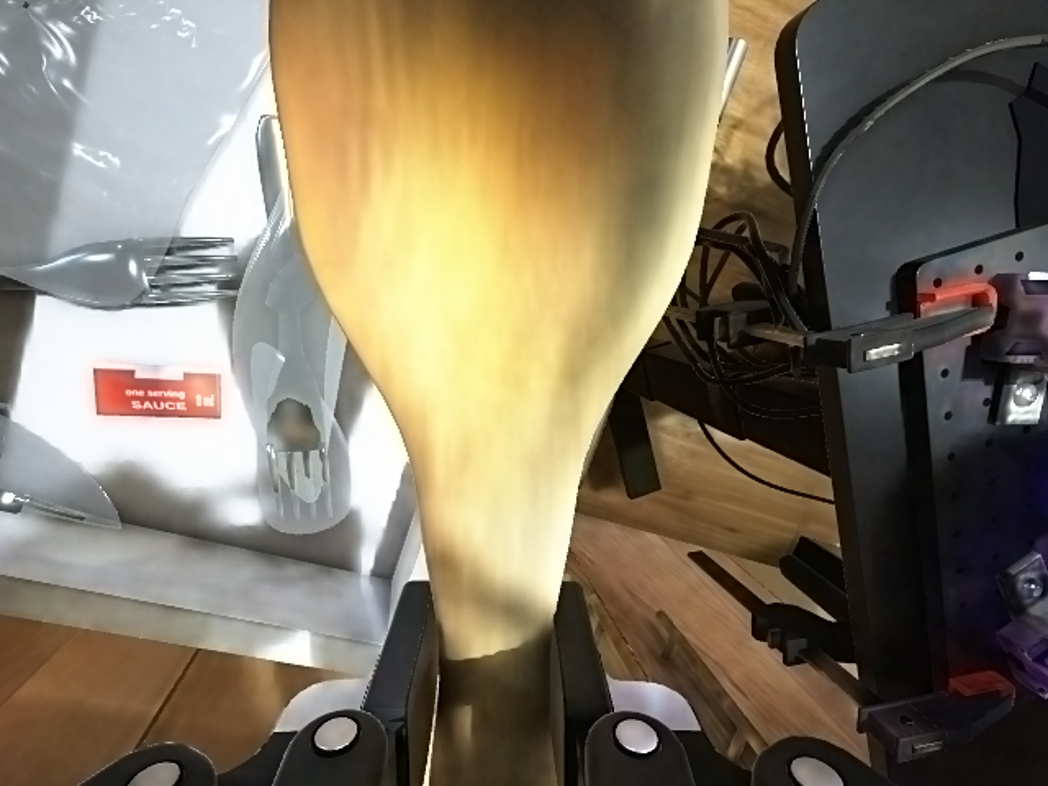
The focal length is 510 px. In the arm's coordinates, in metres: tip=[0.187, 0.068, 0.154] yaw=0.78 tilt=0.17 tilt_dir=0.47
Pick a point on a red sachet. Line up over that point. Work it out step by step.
Red sachet: at (161, 392)
Going straight down, the gripper lands at: (456, 462)
Error right in the image ≈ -0.130 m
Error up in the image ≈ 0.025 m
Image right, in the arm's axes = (cos(yaw), sin(yaw)) = (cos(0.78), sin(0.78)) = (0.711, 0.703)
Image up, in the arm's axes = (-sin(yaw), cos(yaw)) = (-0.703, 0.711)
Move = error right × image right + error up × image up = -0.130 × (0.711, 0.703) + 0.025 × (-0.703, 0.711) = (-0.110, -0.074) m
Goal = tip + move = (0.187, 0.068) + (-0.110, -0.074) = (0.077, -0.006) m
Length of the move = √((-0.110)² + (-0.074)²) = 0.133 m
Already lined up (within 0.02 m)? 0.133 ≥ 0.02, so no
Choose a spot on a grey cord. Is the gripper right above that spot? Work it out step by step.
Grey cord: at (975, 53)
Going straight down, the gripper lands at: (456, 462)
Error right in the image ≈ 0.244 m
Error up in the image ≈ 0.180 m
Image right, in the arm's axes = (cos(yaw), sin(yaw)) = (cos(0.78), sin(0.78)) = (0.711, 0.703)
Image up, in the arm's axes = (-sin(yaw), cos(yaw)) = (-0.703, 0.711)
Move = error right × image right + error up × image up = 0.244 × (0.711, 0.703) + 0.180 × (-0.703, 0.711) = (0.047, 0.300) m
Goal = tip + move = (0.187, 0.068) + (0.047, 0.300) = (0.234, 0.368) m
Length of the move = √(0.047² + 0.300²) = 0.304 m
Lined up (within 0.02 m)? 0.304 ≥ 0.02, so no
